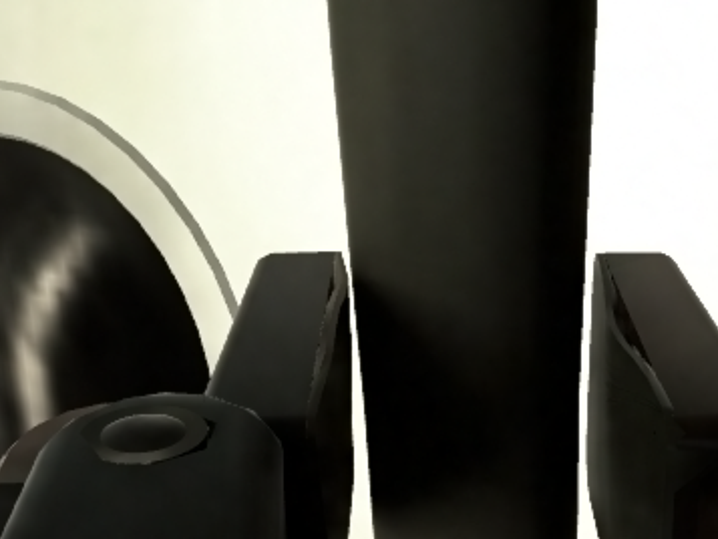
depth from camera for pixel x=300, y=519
0.074 meters.
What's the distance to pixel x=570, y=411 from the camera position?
The camera is 0.102 meters from pixel x=570, y=411.
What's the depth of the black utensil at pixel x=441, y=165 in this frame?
The depth is 0.092 meters.
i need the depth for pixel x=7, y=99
About 0.213 meters from the camera.
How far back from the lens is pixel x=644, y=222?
The camera is 0.169 meters from pixel x=644, y=222.
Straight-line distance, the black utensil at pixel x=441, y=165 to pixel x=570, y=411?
Looks like 0.024 meters.
